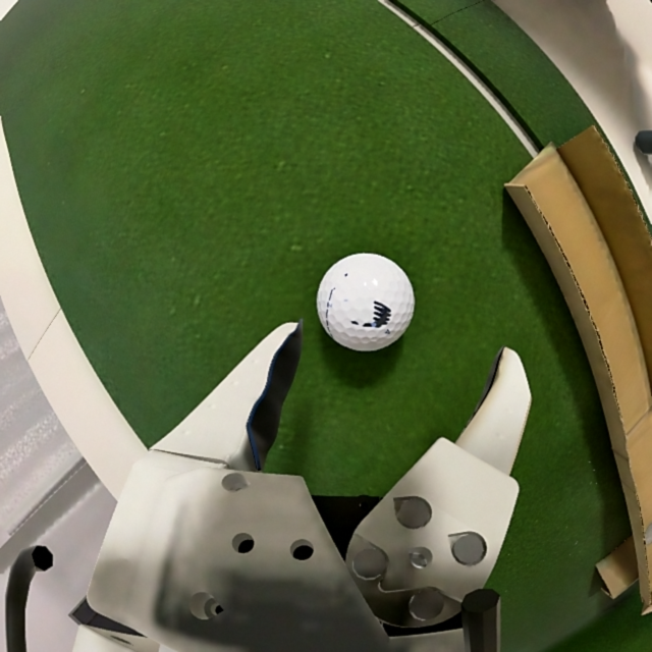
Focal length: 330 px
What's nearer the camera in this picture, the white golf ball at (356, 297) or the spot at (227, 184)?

the white golf ball at (356, 297)

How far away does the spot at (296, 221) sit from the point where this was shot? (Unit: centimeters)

16.2 cm

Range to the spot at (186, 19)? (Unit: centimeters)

14.7 cm

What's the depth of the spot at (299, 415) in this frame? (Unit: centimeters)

17.5 cm

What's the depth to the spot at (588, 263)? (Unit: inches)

5.8 in

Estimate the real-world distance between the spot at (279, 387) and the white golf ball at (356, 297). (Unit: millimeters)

50 mm

